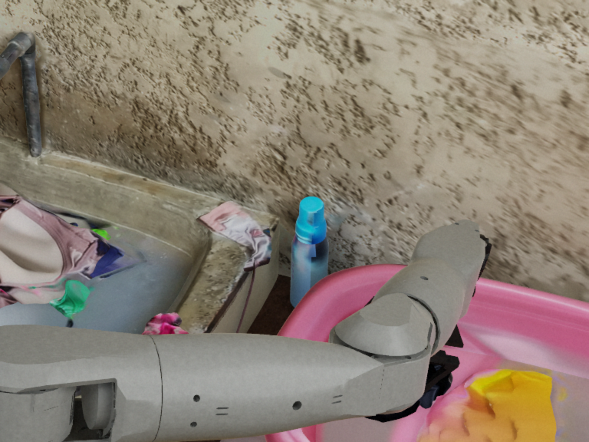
Please tell me the depth of the grey pipe located at (x=26, y=49) as seen from the camera. I need it in metres. A rough figure will do. 2.3
Please tell me the depth of pixel (x=117, y=349) as seen from the camera. I need it in metres. A rough figure will do. 1.5
Please tell me the depth of the pale pink cloth located at (x=231, y=214) as seen from the camera. I need it in metres. A rough figure will do. 2.4
Please tell me the depth of the navy garment located at (x=113, y=260) as seen from the camera. I need it in metres. A rough figure will do. 2.4
Please tell me the depth of pixel (x=28, y=302) as seen from the camera. I need it in metres. A rough figure will do. 2.3
Please tell me the depth of pixel (x=33, y=296) as seen from the camera. I need it in metres. A rough figure will do. 2.3
Pixel (x=268, y=380) — depth in metres? A rough figure will do. 1.5
please estimate depth for pixel (x=192, y=331)
I need it in metres. A rough figure will do. 2.2
